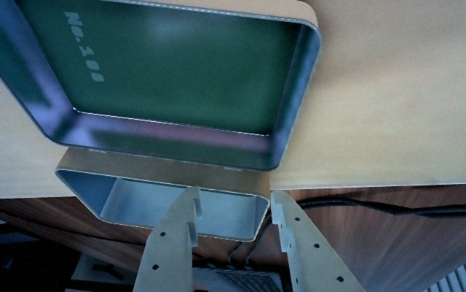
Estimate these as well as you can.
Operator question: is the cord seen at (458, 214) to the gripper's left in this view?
No
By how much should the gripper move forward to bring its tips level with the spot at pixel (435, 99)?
35 mm
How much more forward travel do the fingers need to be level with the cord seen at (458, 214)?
49 mm
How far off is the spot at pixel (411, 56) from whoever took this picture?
98 mm
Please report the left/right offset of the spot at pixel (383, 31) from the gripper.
Right: 55 mm
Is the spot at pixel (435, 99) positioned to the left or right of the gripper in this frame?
Right
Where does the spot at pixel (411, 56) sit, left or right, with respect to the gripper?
Right
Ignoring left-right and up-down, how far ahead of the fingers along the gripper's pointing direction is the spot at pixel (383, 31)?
31 mm
